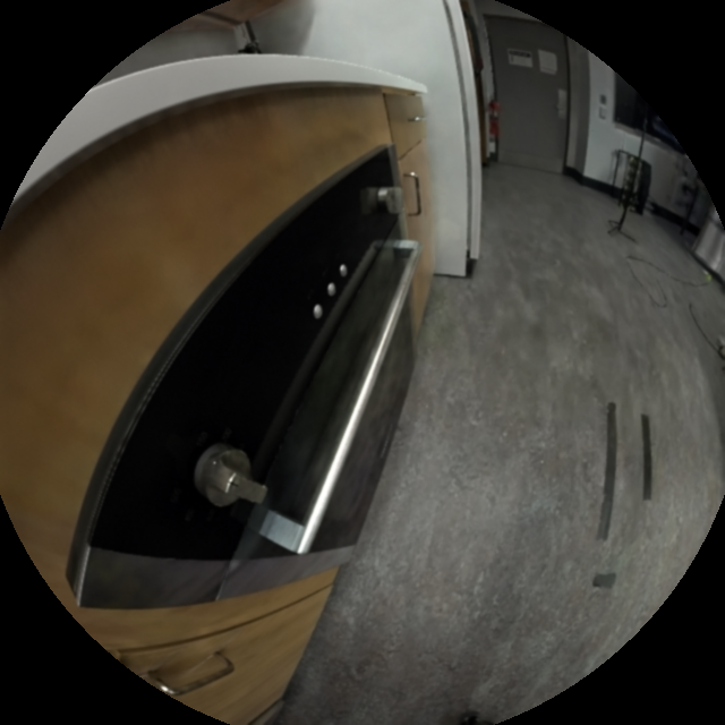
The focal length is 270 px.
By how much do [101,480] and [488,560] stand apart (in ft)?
2.697

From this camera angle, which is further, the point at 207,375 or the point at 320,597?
the point at 320,597

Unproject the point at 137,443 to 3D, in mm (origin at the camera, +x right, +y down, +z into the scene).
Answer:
(-105, 38, 89)

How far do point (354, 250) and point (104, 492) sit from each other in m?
0.291

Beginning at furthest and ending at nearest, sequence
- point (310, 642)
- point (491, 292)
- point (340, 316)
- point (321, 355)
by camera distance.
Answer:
point (491, 292), point (310, 642), point (340, 316), point (321, 355)

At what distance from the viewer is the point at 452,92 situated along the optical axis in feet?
1.693

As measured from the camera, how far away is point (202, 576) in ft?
0.395

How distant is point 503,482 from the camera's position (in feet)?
2.151

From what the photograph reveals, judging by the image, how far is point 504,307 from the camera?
103.5 centimetres

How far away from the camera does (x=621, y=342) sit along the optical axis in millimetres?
795

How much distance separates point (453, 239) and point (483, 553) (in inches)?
46.12

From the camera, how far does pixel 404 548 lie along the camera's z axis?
60.8cm

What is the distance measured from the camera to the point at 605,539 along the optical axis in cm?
43.6

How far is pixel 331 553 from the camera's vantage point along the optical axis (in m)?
0.367

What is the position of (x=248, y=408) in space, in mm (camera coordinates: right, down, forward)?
(-76, 31, 165)

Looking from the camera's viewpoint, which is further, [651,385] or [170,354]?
[651,385]

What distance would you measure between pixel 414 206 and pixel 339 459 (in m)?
0.627
